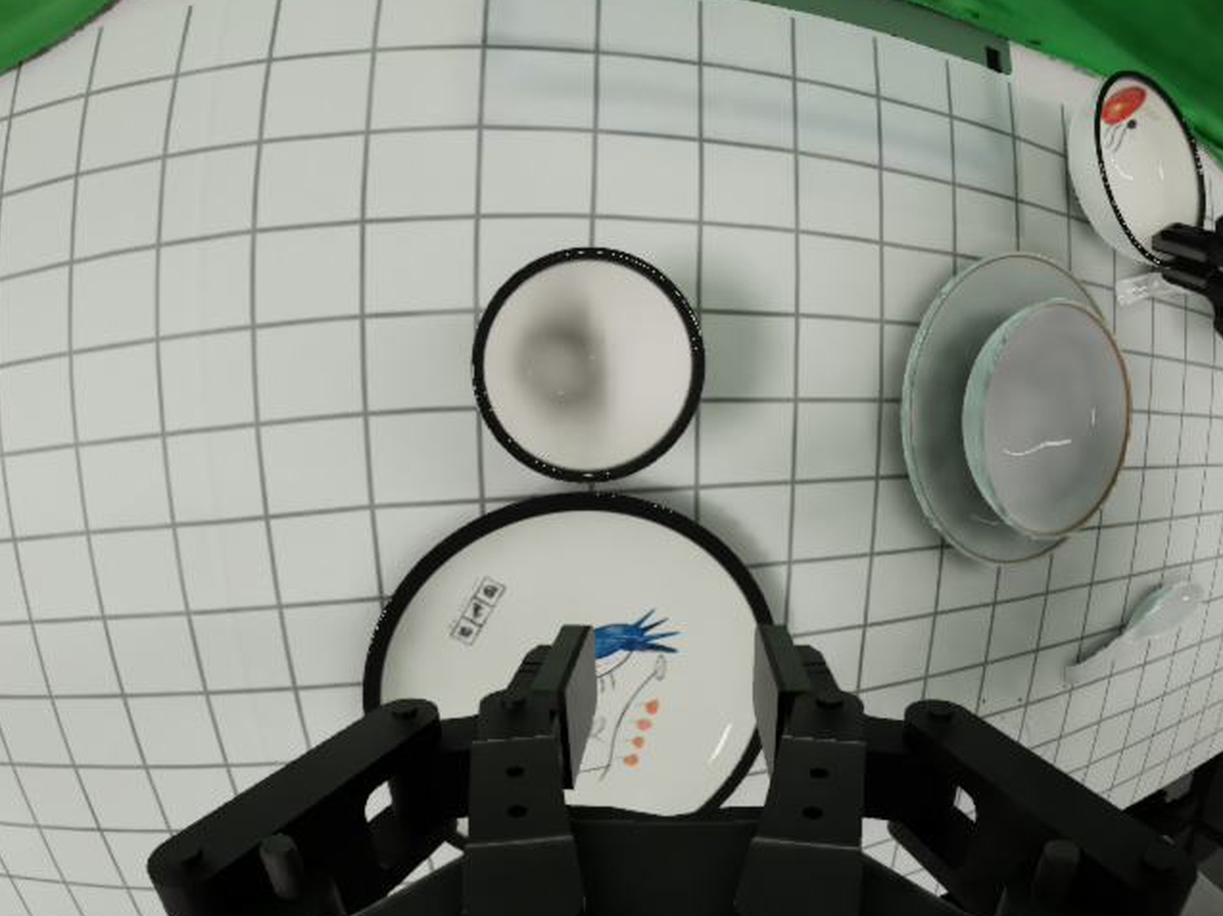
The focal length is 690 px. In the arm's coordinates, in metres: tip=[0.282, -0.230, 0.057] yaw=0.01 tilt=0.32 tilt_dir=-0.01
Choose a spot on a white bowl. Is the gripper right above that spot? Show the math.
White bowl: pixel (1126, 141)
Going straight down, the gripper lands at: (572, 531)
Error right in the picture ~ 0.319 m
Error up in the picture ~ 0.221 m
Picture right, in the arm's axes = (cos(yaw), sin(yaw)) = (cos(0.01), sin(0.01)) = (1.000, 0.010)
Picture up, in the arm's axes = (-sin(yaw), cos(yaw)) = (-0.010, 1.000)
Move = error right * picture right + error up * picture up = 0.319 * (1.000, 0.010) + 0.221 * (-0.010, 1.000) = (0.317, 0.224) m
New position = tip + move = (0.282, -0.230) + (0.317, 0.224) = (0.599, -0.006) m
Length of the move = sqrt(0.317**2 + 0.224**2) = 0.388 m
Lined up (within 0.02 m)? 0.388 >= 0.02, so no
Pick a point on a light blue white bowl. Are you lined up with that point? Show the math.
Light blue white bowl: pixel (1035, 454)
Going straight down, the gripper lands at: (572, 531)
Error right in the picture ~ 0.255 m
Error up in the picture ~ 0.026 m
Picture right, in the arm's axes = (cos(yaw), sin(yaw)) = (cos(0.01), sin(0.01)) = (1.000, 0.010)
Picture up, in the arm's axes = (-sin(yaw), cos(yaw)) = (-0.010, 1.000)
Move = error right * picture right + error up * picture up = 0.255 * (1.000, 0.010) + 0.026 * (-0.010, 1.000) = (0.255, 0.029) m
New position = tip + move = (0.282, -0.230) + (0.255, 0.029) = (0.537, -0.201) m
Length of the move = sqrt(0.255**2 + 0.029**2) = 0.257 m
Lined up (within 0.02 m)? 0.257 >= 0.02, so no
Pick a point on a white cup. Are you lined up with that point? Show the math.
White cup: pixel (607, 392)
Going straight down, the gripper lands at: (572, 531)
Error right in the picture ~ 0.015 m
Error up in the picture ~ 0.058 m
Picture right, in the arm's axes = (cos(yaw), sin(yaw)) = (cos(0.01), sin(0.01)) = (1.000, 0.010)
Picture up, in the arm's axes = (-sin(yaw), cos(yaw)) = (-0.010, 1.000)
Move = error right * picture right + error up * picture up = 0.015 * (1.000, 0.010) + 0.058 * (-0.010, 1.000) = (0.014, 0.058) m
New position = tip + move = (0.282, -0.230) + (0.014, 0.058) = (0.296, -0.172) m
Length of the move = sqrt(0.014**2 + 0.058**2) = 0.060 m
Lined up (within 0.02 m)? 0.060 >= 0.02, so no
